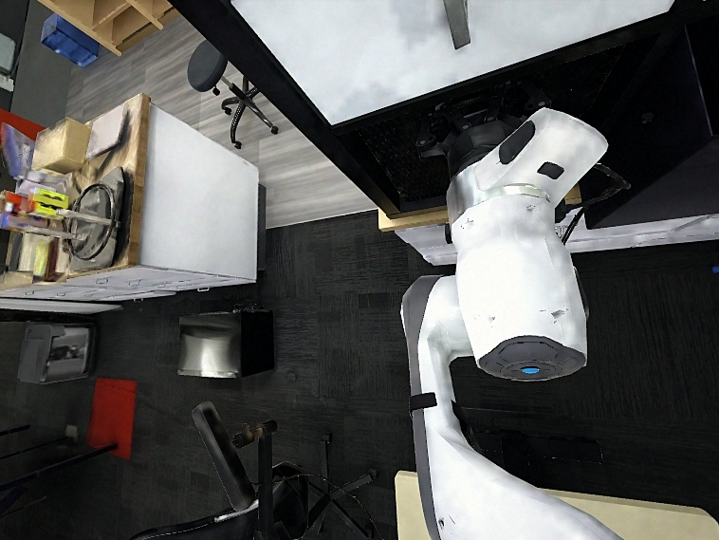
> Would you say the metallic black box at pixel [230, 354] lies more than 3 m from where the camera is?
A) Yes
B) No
B)
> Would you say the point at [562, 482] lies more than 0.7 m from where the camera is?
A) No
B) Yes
B)
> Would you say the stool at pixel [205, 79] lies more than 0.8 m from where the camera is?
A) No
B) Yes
B)
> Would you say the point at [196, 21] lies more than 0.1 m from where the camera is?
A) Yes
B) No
A)
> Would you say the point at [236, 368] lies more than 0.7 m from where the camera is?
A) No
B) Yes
B)
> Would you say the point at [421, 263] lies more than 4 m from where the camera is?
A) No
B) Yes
A)
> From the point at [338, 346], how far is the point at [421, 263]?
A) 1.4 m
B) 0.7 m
B)
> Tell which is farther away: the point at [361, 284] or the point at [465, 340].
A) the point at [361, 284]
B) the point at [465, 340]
A)
